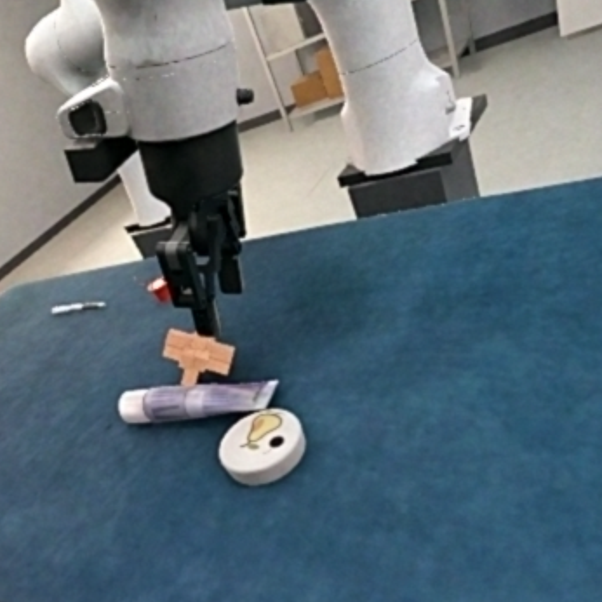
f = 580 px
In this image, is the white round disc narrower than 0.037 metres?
no
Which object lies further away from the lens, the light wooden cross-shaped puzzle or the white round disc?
the light wooden cross-shaped puzzle
